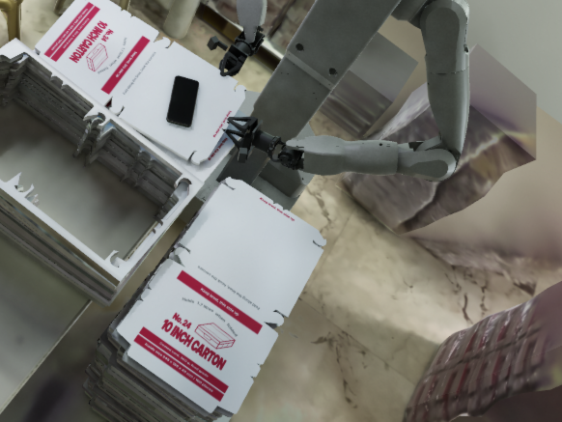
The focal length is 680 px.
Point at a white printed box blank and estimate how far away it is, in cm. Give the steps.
Position in the image: (137, 71)
Opposite edges: (55, 22), (225, 130)
Size in the image = sqrt((225 - 55)^2 + (130 - 22)^2) = 201 px
Physical size: about 62.2 cm
Distance = focal length * physical size / size in the image = 680 * 62.2 / 201 = 210.4 cm
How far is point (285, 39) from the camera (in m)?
3.37
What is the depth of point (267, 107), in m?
2.27
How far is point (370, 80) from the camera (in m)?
3.21
